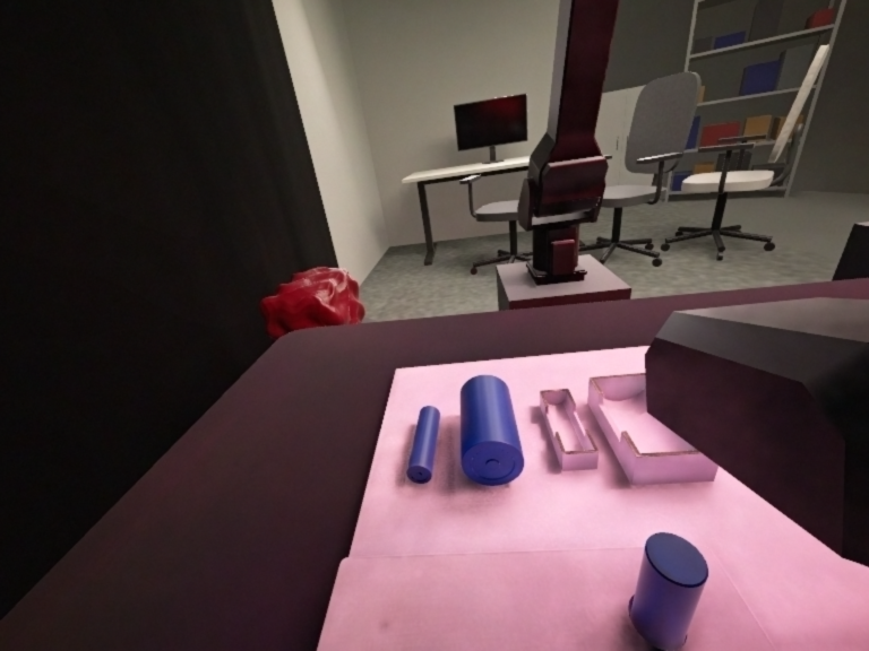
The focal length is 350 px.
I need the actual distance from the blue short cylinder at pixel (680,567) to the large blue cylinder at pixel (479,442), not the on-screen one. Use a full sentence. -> The blue short cylinder at pixel (680,567) and the large blue cylinder at pixel (479,442) are 91 millimetres apart.
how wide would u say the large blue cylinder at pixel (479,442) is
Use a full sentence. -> The large blue cylinder at pixel (479,442) has a width of 32 millimetres.
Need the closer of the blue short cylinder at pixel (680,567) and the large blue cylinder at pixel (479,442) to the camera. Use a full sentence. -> Between the large blue cylinder at pixel (479,442) and the blue short cylinder at pixel (680,567), the nearer to the camera turns out to be the blue short cylinder.
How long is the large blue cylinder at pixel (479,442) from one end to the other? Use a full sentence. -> The true length of the large blue cylinder at pixel (479,442), not its pixel size, is 65 millimetres.
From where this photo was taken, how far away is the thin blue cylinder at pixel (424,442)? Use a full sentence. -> Judging by eye, the thin blue cylinder at pixel (424,442) is 207 millimetres from the camera.
